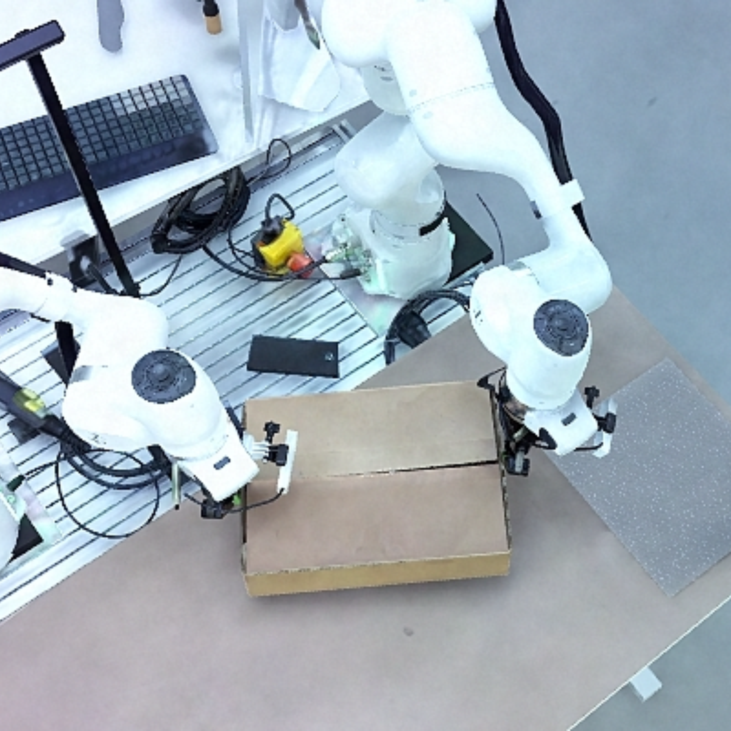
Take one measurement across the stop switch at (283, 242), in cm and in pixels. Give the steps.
Physical size ~ 8.4 cm
Opposite edges: (255, 255), (301, 235)
Size in pixels = sqrt((301 - 255)**2 + (255 - 235)**2) = 50 px
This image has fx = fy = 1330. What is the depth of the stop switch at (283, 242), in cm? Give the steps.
Depth = focal length * physical size / size in pixels = 1330 * 8.4 / 50 = 223.4 cm
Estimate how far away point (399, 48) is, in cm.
157.4
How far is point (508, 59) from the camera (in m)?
1.70
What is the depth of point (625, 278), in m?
3.23
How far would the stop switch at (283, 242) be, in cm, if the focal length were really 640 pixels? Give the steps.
Depth = focal length * physical size / size in pixels = 640 * 8.4 / 50 = 107.5 cm
